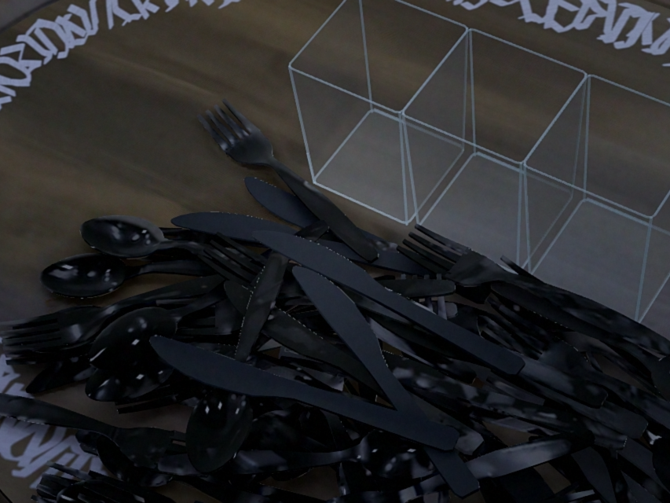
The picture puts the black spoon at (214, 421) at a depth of 32.0 in.
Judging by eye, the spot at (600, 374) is 32.7 in from the camera.
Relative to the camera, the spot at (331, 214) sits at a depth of 36.6 in.
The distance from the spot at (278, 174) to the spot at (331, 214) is 1.8 in.
